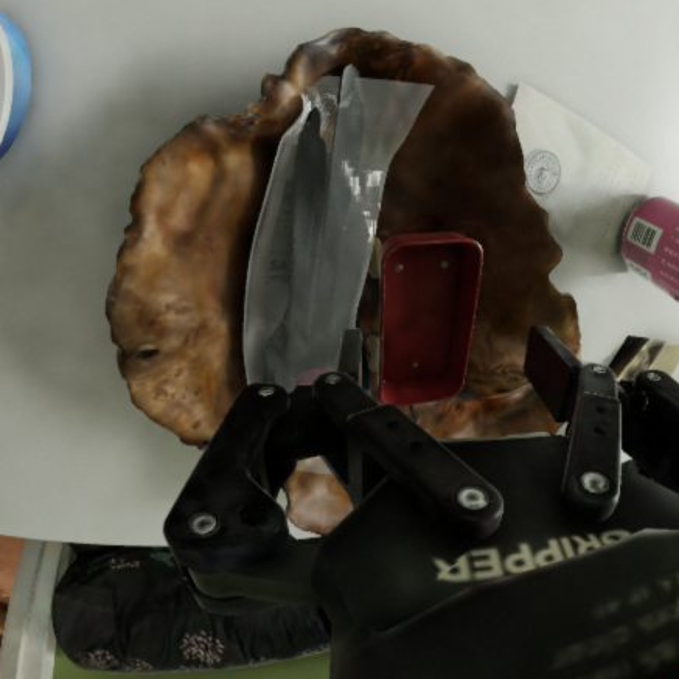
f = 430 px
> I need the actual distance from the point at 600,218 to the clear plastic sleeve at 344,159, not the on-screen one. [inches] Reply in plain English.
Between the point at 600,218 and the clear plastic sleeve at 344,159, the distance is 7.9 inches.
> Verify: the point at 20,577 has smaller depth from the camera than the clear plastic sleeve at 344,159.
No.
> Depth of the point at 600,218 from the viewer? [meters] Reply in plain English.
Looking through the camera, the point at 600,218 is about 0.251 meters away.
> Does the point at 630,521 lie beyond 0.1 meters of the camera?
No.
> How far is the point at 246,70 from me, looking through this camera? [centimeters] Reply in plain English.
From where the picture was taken, the point at 246,70 is about 17.3 centimeters away.
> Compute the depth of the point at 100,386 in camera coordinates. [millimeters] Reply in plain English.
Seen from the camera, the point at 100,386 lies at a depth of 253 millimeters.
